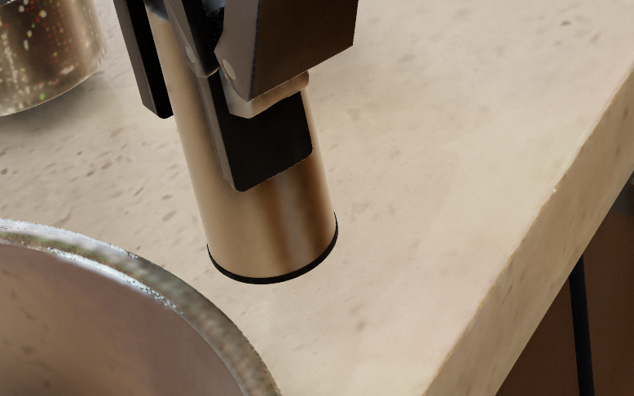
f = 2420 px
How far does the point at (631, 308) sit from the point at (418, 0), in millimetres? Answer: 136
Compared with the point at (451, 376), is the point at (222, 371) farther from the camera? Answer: No
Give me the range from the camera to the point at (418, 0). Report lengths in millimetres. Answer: 727
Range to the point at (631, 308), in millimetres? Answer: 792
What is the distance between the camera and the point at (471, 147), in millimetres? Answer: 674
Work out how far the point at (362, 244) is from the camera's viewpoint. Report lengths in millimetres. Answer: 650
